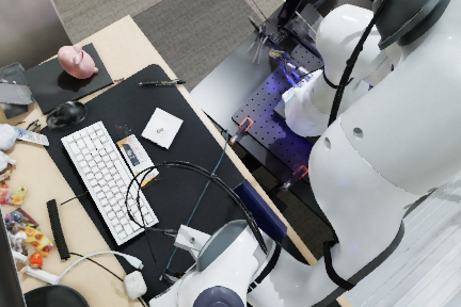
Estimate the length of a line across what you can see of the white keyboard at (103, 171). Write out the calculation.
Real span ≈ 31.5 cm
Edge pixels: (81, 130), (138, 234)
Span in the image = √((138 − 81)² + (234 − 130)²) = 119 px
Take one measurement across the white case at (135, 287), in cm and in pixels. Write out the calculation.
Real span ≈ 5.9 cm
Edge pixels: (130, 273), (139, 296)
Span in the image = √((139 − 130)² + (296 − 273)²) = 25 px
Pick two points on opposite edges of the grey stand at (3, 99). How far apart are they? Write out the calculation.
Real span ≈ 14.9 cm
Edge pixels: (0, 68), (6, 118)
Span in the image = √((6 − 0)² + (118 − 68)²) = 50 px
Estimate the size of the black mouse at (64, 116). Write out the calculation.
Real span ≈ 11.4 cm
Edge pixels: (47, 125), (85, 106)
Span in the image = √((85 − 47)² + (125 − 106)²) = 42 px
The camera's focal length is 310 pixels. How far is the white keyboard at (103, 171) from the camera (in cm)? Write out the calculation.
Depth = focal length × real span / span in the image = 310 × 31.5 / 119 = 82.1 cm
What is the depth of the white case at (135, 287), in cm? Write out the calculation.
Depth = focal length × real span / span in the image = 310 × 5.9 / 25 = 73.2 cm
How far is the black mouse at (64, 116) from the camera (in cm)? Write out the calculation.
Depth = focal length × real span / span in the image = 310 × 11.4 / 42 = 84.1 cm
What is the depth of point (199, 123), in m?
0.915
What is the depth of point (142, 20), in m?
1.838
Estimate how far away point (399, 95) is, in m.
0.266
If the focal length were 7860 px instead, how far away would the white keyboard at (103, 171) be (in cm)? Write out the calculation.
Depth = focal length × real span / span in the image = 7860 × 31.5 / 119 = 2080.6 cm
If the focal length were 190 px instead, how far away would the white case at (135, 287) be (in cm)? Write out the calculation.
Depth = focal length × real span / span in the image = 190 × 5.9 / 25 = 44.8 cm
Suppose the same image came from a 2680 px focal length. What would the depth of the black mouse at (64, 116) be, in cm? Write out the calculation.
Depth = focal length × real span / span in the image = 2680 × 11.4 / 42 = 727.4 cm
